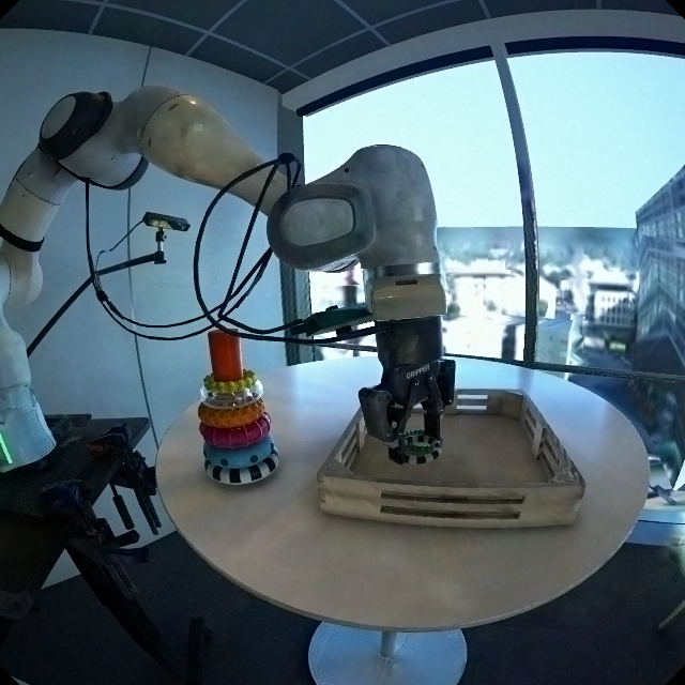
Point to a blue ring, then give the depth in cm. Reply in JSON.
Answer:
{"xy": [263, 451], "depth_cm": 38.4}

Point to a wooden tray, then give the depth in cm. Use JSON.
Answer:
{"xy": [498, 441], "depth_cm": 44.3}

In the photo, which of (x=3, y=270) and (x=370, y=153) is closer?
(x=370, y=153)

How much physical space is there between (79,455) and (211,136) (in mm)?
620

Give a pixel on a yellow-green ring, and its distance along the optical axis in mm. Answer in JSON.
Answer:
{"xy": [249, 374], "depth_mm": 402}

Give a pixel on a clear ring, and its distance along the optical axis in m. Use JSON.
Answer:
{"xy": [232, 397], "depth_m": 0.359}

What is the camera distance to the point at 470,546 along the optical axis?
0.254 m

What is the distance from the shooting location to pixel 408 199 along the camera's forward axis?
11.23 inches

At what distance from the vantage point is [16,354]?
1.211 feet

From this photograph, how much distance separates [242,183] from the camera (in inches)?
15.55

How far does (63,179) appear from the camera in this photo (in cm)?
33.5

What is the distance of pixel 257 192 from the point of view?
406 millimetres

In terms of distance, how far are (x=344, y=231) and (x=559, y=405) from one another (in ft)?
1.851

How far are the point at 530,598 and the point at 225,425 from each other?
1.189 ft

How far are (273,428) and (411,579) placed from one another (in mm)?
373

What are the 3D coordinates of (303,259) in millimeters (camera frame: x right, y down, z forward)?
(-38, -81, 309)

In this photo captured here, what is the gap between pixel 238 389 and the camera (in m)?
0.370

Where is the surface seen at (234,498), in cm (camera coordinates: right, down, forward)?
(-13.0, 18.9, 34.8)

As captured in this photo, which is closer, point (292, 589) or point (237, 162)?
point (292, 589)

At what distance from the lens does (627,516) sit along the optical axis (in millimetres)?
225

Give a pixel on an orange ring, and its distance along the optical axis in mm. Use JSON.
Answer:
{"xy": [209, 419], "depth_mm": 357}

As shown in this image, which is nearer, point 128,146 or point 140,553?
point 128,146

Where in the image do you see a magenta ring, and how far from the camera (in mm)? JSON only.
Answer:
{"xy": [230, 437], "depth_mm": 360}
